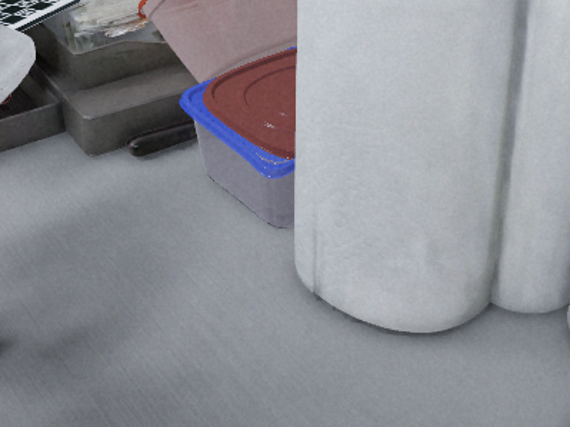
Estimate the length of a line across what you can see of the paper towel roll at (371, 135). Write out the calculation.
Real size ≈ 15.4 cm
Edge pixels: (295, 134), (506, 137)
Size in pixels = √((506 − 295)² + (137 − 134)²) = 211 px
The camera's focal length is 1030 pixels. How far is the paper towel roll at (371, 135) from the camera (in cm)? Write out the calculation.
Distance from the camera = focal length × real size / size in pixels = 1030 × 15.4 / 211 = 75.2 cm
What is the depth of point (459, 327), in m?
0.818
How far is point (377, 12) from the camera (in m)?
0.677
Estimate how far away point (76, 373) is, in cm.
78.4
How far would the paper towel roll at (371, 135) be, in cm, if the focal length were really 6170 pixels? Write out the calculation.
Distance from the camera = focal length × real size / size in pixels = 6170 × 15.4 / 211 = 450.3 cm
